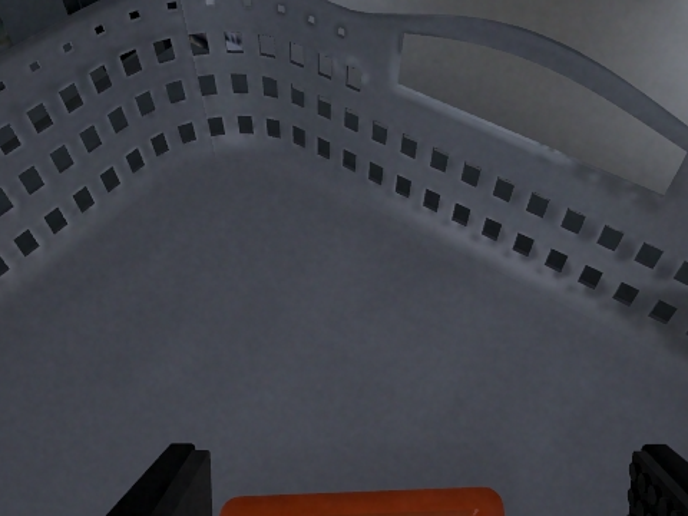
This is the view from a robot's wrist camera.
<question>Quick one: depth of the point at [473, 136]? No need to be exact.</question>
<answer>~21 cm</answer>
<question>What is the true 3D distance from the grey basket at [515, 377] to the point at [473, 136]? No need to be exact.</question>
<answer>~8 cm</answer>
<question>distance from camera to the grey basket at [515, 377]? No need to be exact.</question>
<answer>~21 cm</answer>
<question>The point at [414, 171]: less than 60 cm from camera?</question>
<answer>yes</answer>
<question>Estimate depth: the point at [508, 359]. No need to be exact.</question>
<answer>~21 cm</answer>
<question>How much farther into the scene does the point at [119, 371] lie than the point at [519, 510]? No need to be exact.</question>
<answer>~3 cm</answer>
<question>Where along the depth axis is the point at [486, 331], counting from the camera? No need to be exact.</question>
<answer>~22 cm</answer>
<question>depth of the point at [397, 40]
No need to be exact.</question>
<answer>~20 cm</answer>
